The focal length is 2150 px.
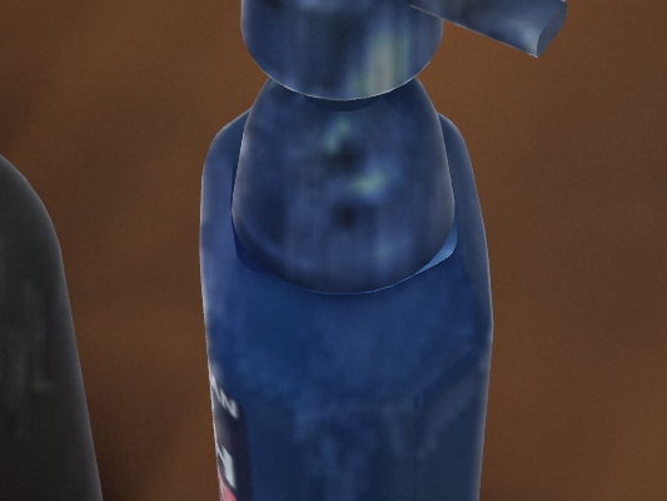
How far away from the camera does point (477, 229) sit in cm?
38.8

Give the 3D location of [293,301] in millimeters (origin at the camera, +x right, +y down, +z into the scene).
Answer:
(-7, 9, 371)

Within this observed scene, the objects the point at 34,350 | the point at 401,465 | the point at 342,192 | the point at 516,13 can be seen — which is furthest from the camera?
the point at 34,350

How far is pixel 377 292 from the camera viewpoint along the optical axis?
0.37 meters

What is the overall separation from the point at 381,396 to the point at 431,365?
1.1 cm

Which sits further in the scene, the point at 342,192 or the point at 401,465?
the point at 401,465

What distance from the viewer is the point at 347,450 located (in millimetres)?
371

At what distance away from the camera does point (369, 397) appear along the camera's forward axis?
14.34 inches

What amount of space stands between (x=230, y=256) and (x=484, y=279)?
45 mm

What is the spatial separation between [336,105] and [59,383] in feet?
0.46

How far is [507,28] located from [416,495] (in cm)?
10.6

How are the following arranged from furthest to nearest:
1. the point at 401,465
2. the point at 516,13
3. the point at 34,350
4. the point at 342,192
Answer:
the point at 34,350 > the point at 401,465 > the point at 342,192 > the point at 516,13

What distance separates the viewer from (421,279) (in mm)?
373

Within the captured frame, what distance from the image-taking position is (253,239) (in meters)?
0.37

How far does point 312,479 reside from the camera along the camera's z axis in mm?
382

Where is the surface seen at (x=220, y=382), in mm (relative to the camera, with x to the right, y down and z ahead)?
(-20, 23, 379)

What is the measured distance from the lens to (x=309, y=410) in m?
0.37

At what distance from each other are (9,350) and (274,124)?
11.0cm

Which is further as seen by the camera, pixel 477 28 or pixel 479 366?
pixel 479 366

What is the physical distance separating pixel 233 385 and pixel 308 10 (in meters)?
0.08

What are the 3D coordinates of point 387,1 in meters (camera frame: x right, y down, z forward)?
(0.008, -0.038, 0.325)

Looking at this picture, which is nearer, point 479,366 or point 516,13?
point 516,13

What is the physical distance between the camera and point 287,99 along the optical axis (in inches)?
14.06
